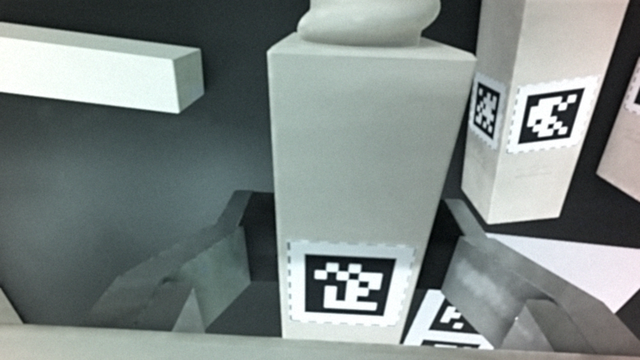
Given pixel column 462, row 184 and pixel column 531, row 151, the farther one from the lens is pixel column 462, row 184.
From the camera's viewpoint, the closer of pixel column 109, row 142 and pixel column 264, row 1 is pixel column 264, row 1.
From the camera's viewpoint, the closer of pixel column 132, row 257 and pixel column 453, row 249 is pixel column 453, row 249.
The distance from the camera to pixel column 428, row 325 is two hundred twenty-nine millimetres.
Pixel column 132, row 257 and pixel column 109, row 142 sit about eighty-four millimetres from each other.
